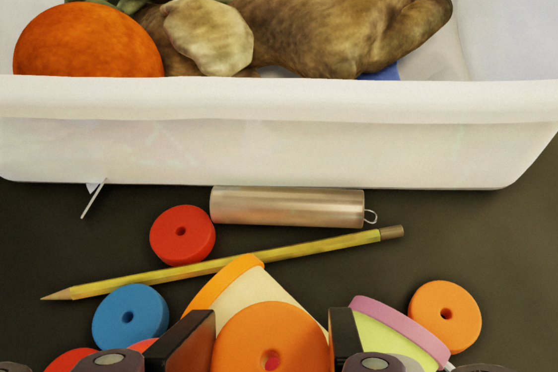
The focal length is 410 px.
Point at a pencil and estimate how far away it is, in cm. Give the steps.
Location: (321, 243)
Edges: (40, 299), (403, 229)
Size in pixels = √((403 - 40)² + (299 - 229)²) = 370 px
Real size ≈ 19.5 cm
Distance = focal length × real size / size in pixels = 410 × 19.5 / 370 = 21.6 cm
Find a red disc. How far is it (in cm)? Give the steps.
Location: (174, 246)
Edges: (150, 241), (214, 229)
Size in pixels = √((214 - 150)² + (241 - 229)²) = 65 px
Real size ≈ 3.5 cm
Distance = focal length × real size / size in pixels = 410 × 3.5 / 65 = 22.1 cm
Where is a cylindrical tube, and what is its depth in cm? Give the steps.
Location: (295, 213)
Edges: (209, 203), (367, 209)
Size in pixels = √((367 - 209)² + (209 - 203)²) = 158 px
Real size ≈ 8.6 cm
Distance = focal length × real size / size in pixels = 410 × 8.6 / 158 = 22.3 cm
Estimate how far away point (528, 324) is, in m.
0.212
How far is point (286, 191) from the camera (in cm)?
22.9
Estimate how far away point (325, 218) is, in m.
0.226
